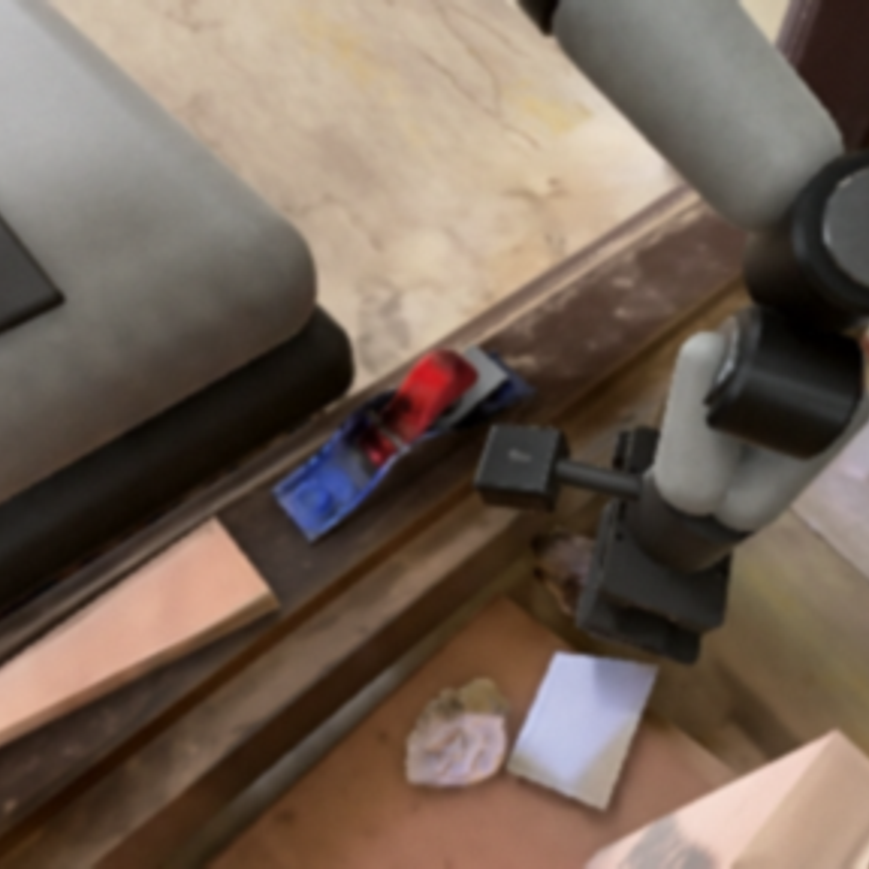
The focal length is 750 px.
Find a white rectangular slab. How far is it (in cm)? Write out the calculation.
Position in the image: (580, 725)
Opposite edges: (555, 789), (604, 658)
Apparent size = sqrt((604 - 555)^2 + (789 - 658)^2) = 140 px
True size: about 7.9 cm
Distance from the camera = focal length * true size / apparent size = 750 * 7.9 / 140 = 42.3 cm
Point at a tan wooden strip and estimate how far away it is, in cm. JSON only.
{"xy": [98, 644], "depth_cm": 37.6}
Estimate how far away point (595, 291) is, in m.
0.552
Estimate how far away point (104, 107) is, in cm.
48.2
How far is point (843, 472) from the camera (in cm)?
56.6
